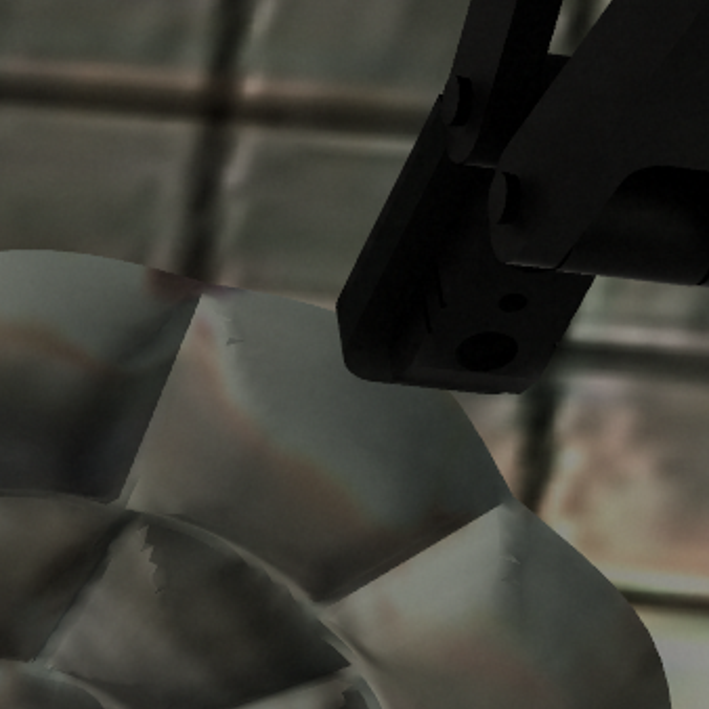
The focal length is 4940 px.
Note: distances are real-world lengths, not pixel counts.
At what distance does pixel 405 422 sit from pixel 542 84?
0.172 meters

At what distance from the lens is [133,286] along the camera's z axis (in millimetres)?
654

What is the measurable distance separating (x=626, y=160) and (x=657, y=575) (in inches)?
7.61

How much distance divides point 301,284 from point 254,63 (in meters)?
0.040

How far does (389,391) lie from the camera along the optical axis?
0.646 meters

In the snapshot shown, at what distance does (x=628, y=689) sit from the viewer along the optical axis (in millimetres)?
616

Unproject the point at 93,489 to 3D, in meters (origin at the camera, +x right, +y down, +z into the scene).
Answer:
(-0.034, 0.017, 0.638)

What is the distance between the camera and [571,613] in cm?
62.4

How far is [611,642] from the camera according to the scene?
0.620 m

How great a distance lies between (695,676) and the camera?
0.625 meters

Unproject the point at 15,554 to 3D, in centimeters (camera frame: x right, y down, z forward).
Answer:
(-4.3, 2.6, 63.1)

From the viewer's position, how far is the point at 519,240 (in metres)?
0.462

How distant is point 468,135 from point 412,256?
2.5cm

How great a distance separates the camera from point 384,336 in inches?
20.09

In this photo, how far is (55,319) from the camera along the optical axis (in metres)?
0.656

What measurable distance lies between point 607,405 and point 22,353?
0.255ft

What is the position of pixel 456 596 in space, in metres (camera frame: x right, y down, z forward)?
(0.013, 0.031, 0.626)
